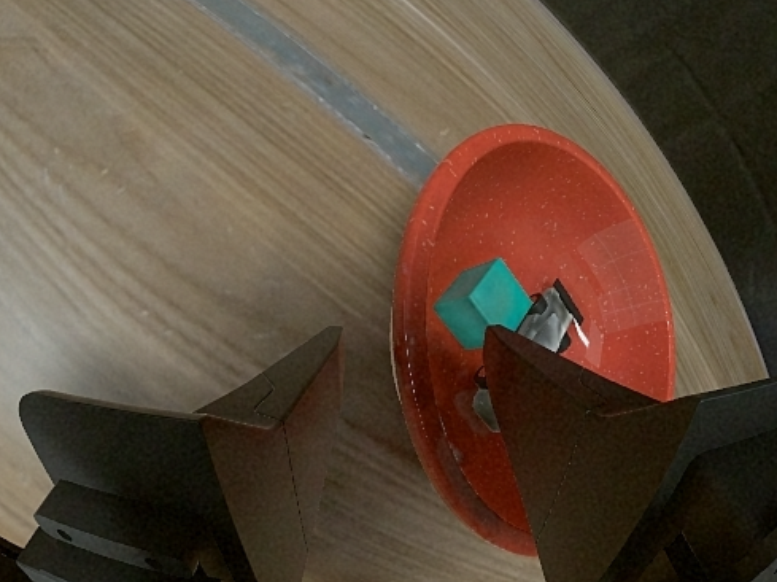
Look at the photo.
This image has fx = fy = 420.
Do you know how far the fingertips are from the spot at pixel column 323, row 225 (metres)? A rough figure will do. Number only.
0.07
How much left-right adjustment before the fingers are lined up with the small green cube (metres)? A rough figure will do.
0.03 right
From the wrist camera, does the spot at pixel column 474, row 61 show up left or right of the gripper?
right
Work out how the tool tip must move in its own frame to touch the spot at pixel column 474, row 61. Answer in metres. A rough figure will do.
0.05 right, 0.10 up and 0.17 forward
